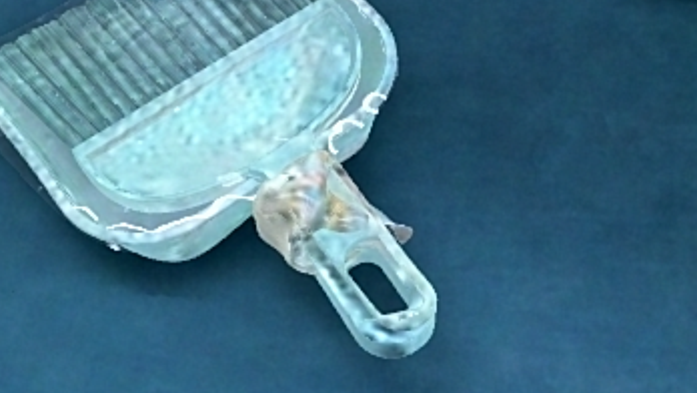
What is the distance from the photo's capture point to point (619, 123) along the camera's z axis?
422 mm

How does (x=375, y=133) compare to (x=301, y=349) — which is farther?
(x=375, y=133)

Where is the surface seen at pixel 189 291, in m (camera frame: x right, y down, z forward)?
(-0.058, 0.034, 0.389)

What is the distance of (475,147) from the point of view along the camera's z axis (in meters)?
0.416

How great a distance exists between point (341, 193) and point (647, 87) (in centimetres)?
14.2

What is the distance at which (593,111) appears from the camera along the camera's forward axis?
0.424 m

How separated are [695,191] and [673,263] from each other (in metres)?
0.031

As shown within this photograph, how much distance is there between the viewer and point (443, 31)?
0.439 meters

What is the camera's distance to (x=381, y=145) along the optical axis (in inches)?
16.38

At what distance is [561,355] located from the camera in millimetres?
382

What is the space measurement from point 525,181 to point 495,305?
5.1 cm

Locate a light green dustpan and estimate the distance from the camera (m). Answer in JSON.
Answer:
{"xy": [111, 123], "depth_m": 0.385}

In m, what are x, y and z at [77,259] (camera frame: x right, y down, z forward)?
(-0.100, 0.023, 0.394)

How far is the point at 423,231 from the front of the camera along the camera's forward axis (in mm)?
401

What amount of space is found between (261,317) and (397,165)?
7.9 cm

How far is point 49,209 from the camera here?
402 millimetres
